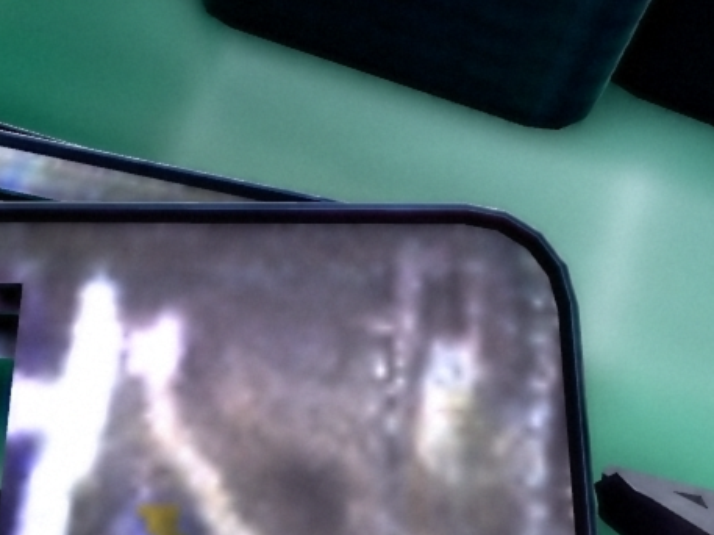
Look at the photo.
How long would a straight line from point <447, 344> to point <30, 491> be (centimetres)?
4.3
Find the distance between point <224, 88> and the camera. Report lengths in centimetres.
17.3
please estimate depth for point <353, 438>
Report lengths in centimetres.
9.2
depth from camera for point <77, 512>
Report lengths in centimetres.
9.0
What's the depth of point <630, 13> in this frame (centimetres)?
14.3
